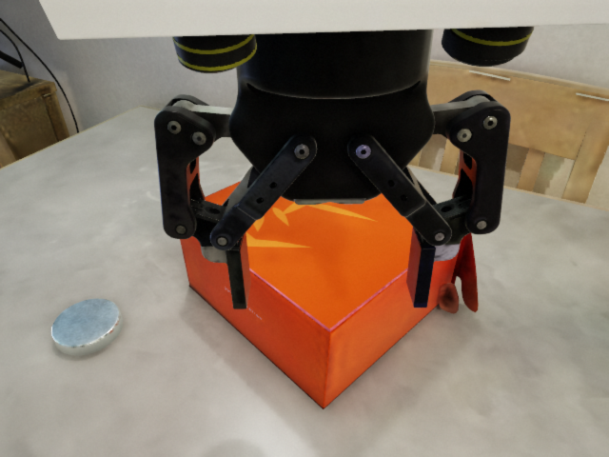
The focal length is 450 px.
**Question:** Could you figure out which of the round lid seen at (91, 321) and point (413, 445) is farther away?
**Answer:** The round lid seen at (91, 321)

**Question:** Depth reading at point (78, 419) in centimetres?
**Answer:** About 37.1 cm

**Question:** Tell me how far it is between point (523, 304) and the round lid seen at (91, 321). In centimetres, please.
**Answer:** About 44.4 cm

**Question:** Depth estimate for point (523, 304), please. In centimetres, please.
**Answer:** About 47.9 cm

